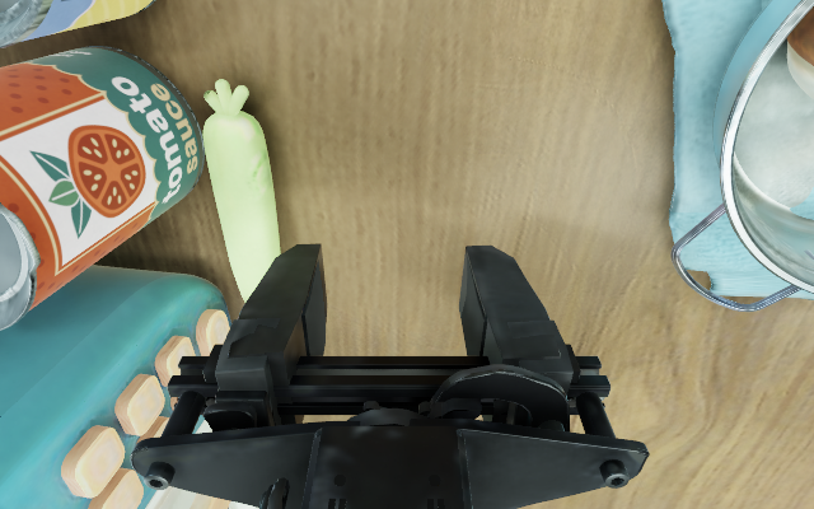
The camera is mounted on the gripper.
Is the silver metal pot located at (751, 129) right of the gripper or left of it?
right
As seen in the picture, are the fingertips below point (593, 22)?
yes
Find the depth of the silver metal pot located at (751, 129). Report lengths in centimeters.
15.2 cm
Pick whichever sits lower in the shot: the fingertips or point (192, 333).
point (192, 333)
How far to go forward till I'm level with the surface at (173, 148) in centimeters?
4.3 cm
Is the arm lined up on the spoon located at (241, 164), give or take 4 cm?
no
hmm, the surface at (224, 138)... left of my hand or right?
left
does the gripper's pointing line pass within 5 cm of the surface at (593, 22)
no
